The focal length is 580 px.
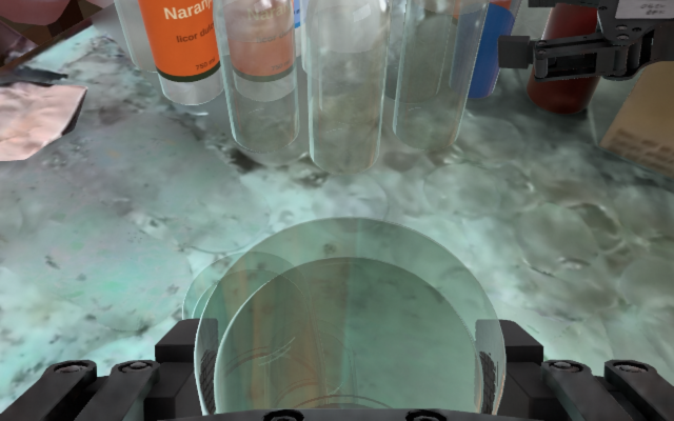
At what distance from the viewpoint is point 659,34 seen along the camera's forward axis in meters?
0.325

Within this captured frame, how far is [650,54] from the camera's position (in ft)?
1.102

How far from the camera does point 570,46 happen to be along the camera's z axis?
1.081 feet

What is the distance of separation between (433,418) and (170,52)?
0.580 metres

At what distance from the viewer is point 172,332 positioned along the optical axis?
11.1cm

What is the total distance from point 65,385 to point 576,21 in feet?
1.929

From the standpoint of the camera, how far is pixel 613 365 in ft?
0.312

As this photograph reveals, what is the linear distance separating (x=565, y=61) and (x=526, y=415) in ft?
0.975

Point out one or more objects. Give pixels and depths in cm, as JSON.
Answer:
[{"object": "glass bottle", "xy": [268, 77], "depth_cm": 52.5}]

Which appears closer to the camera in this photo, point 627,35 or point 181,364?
point 181,364

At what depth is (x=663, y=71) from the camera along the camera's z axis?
0.514 m

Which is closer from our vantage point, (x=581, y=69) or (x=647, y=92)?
(x=581, y=69)

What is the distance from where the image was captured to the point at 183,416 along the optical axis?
9.4cm

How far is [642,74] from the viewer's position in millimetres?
528

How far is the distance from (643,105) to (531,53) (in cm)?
26.5

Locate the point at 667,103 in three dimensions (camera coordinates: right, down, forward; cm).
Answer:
(30.1, -9.7, 53.2)

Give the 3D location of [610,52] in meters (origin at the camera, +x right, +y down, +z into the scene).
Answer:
(0.151, -0.088, 0.323)

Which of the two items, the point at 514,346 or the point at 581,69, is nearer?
the point at 514,346
